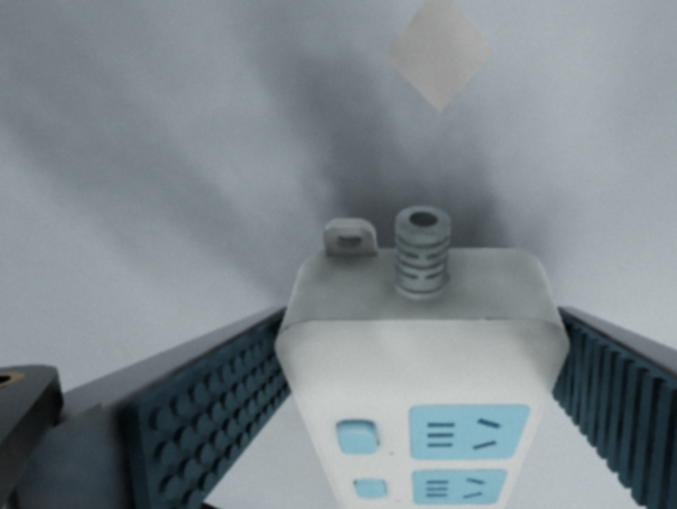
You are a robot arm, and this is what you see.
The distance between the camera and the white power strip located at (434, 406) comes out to 9.5 cm.
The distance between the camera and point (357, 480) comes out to 13.0 cm.
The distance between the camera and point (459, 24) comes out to 6.7 cm.
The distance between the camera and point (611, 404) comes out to 5.8 cm.
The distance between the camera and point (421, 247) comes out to 7.6 cm.
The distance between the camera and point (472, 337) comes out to 7.7 cm.
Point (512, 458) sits 10.7 cm from the camera.
